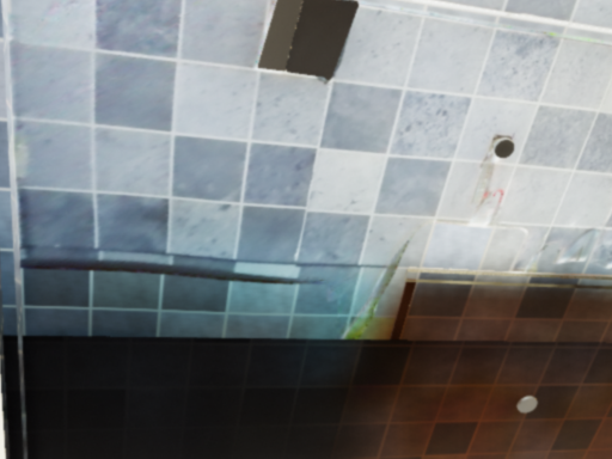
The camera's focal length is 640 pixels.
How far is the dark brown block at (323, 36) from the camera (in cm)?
89.8
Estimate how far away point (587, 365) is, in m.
1.346
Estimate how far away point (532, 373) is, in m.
1.325
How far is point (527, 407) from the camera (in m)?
1.364
